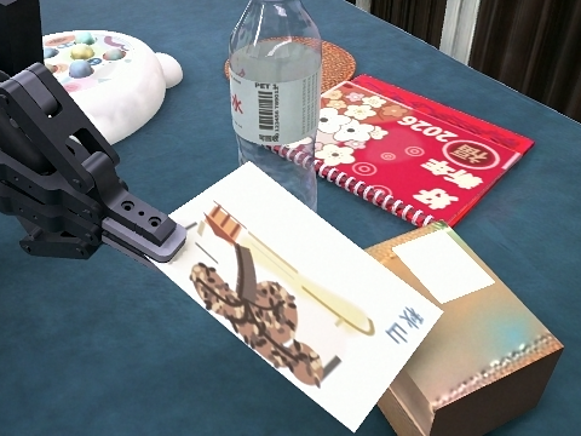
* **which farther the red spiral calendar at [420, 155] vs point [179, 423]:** The red spiral calendar at [420, 155].
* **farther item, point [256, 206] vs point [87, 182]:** Point [256, 206].
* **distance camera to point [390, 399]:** 33.8 cm.
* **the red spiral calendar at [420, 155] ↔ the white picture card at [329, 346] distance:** 30.8 cm.
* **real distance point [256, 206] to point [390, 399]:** 13.7 cm.
